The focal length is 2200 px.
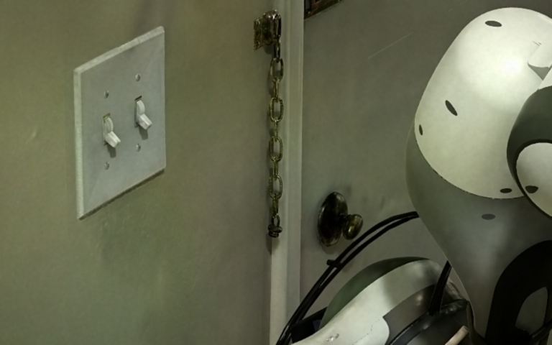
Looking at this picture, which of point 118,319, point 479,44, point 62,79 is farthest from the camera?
point 118,319

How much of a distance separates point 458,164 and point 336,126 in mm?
603

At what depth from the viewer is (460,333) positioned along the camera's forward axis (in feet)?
5.45

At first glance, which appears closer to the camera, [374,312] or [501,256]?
[501,256]

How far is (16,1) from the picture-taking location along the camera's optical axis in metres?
1.62

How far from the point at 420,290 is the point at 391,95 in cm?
50.7

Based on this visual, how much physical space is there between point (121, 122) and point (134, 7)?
93 millimetres

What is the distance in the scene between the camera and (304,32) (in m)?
2.03

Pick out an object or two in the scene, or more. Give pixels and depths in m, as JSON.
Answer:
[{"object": "door chain", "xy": [276, 228], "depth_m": 2.016}, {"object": "door hardware", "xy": [264, 23], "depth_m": 1.946}, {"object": "switch plate", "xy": [120, 67], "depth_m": 1.755}, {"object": "light switch toggle", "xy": [112, 136], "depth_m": 1.755}]

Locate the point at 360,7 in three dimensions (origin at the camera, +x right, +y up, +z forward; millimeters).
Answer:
(81, 159, 2122)

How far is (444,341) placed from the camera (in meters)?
1.72

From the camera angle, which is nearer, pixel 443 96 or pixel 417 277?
pixel 443 96

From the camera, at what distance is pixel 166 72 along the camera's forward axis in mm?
1828

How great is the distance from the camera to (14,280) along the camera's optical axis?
1685 mm

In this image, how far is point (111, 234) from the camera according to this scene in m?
1.80

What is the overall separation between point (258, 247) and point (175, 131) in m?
0.21

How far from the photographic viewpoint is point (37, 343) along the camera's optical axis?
173.2cm

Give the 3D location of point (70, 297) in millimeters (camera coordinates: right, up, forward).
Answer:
(-165, -100, 1762)
